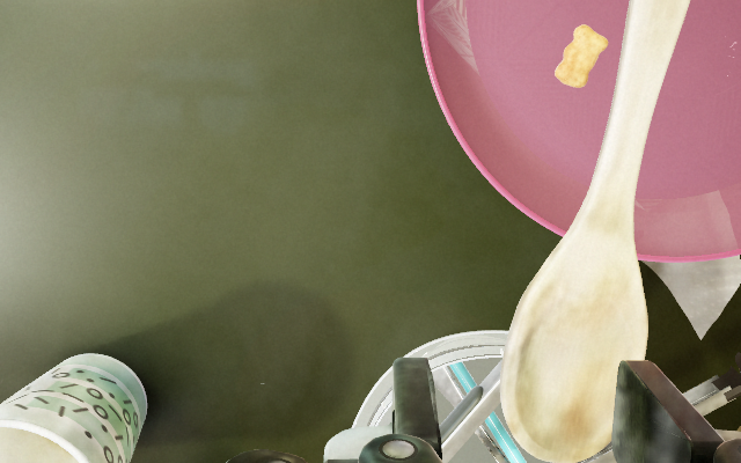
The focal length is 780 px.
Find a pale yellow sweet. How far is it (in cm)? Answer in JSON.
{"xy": [571, 75], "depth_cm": 27.4}
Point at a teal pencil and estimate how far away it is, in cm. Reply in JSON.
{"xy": [497, 424], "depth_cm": 41.7}
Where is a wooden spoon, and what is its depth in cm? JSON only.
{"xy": [552, 351], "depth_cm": 27.6}
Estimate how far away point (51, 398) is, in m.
0.36
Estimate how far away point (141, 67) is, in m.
0.41
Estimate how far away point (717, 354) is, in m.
0.44
